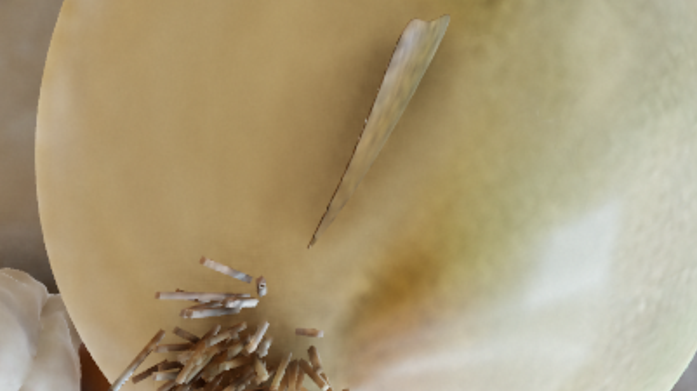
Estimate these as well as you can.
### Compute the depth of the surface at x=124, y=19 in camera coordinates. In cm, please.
That's 15 cm.

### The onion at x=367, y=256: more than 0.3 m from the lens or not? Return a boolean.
False

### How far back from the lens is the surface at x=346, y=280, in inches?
Somewhere near 5 in.

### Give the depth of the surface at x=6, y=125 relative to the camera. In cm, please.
I'd say 24 cm.

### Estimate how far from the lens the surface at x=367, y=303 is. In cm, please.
I'd estimate 14 cm.

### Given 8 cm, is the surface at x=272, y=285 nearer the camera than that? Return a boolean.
False

